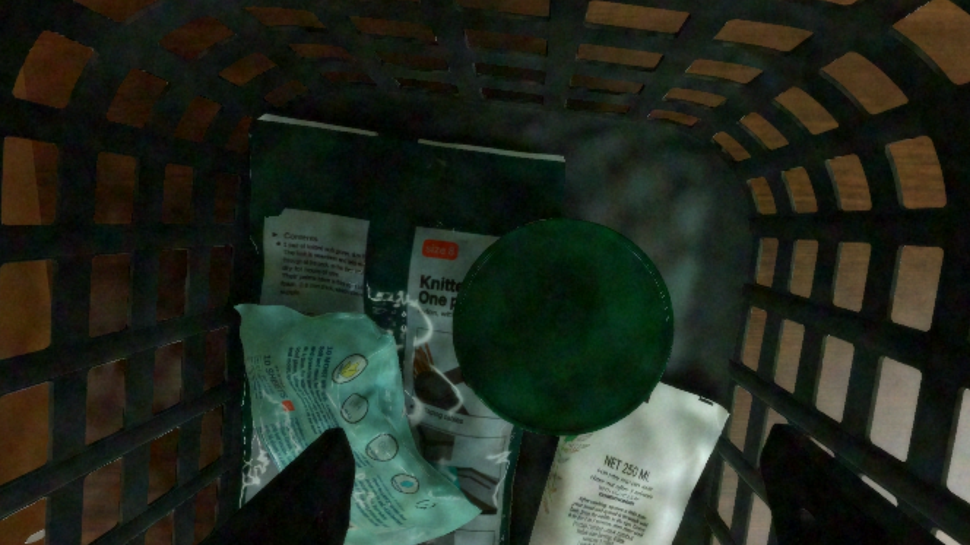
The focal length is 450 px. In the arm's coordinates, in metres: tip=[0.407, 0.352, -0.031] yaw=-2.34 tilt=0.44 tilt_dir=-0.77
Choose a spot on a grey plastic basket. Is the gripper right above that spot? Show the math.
Grey plastic basket: at (718, 253)
Where the gripper would land: (552, 381)
Gap right in the image ≈ 0.083 m
Gap up in the image ≈ 0.032 m
Image right, in the arm's axes = (cos(yaw), sin(yaw)) = (cos(-2.34), sin(-2.34)) = (-0.696, -0.718)
Image up, in the arm's axes = (-sin(yaw), cos(yaw)) = (0.718, -0.696)
Move = gap right · image right + gap up · image up = 0.083 · (-0.696, -0.718) + 0.032 · (0.718, -0.696) = (-0.035, -0.082) m
New position = tip + move = (0.407, 0.352) + (-0.035, -0.082) = (0.372, 0.270) m
Length of the move = √((-0.035)² + (-0.082)²) = 0.089 m
Lined up (within 0.02 m)? 0.089 ≥ 0.02, so no
